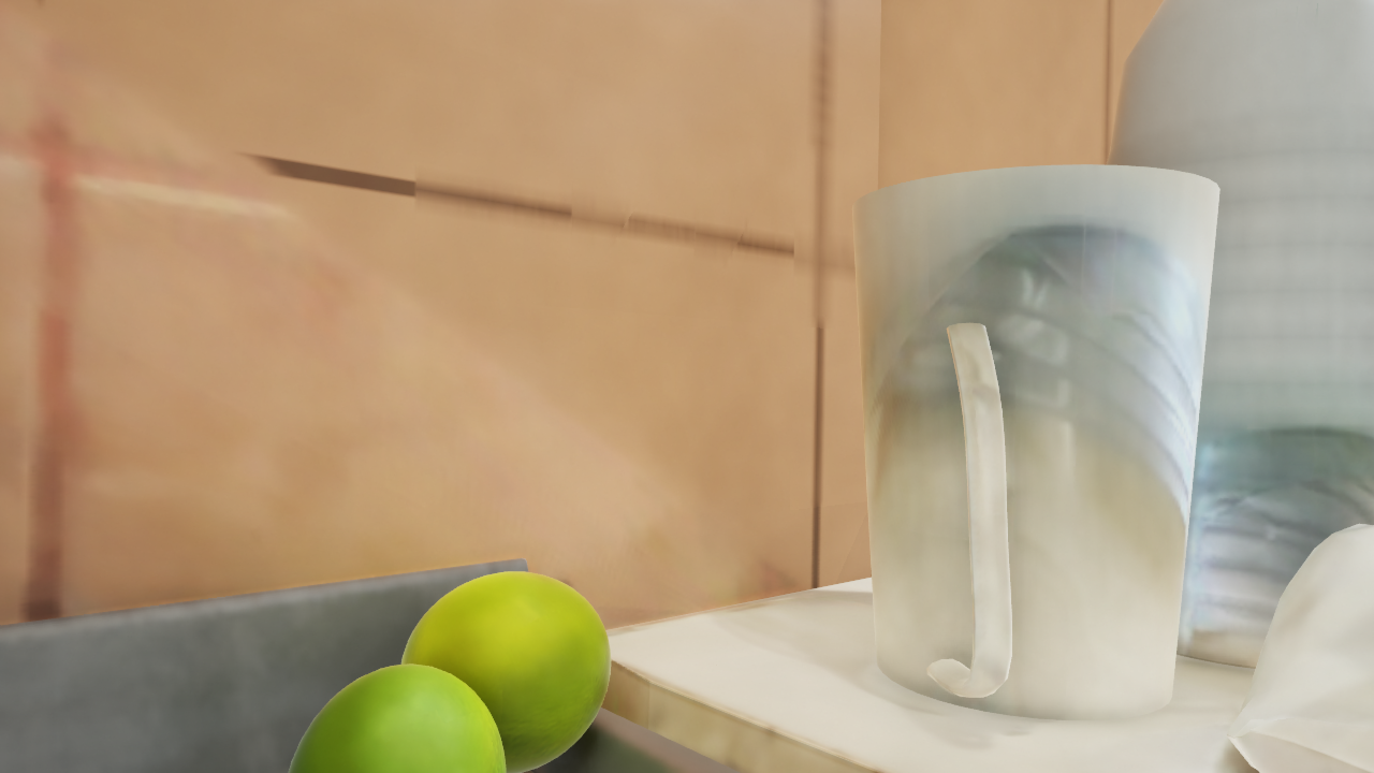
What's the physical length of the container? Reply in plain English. 17.7 centimeters, roughly.
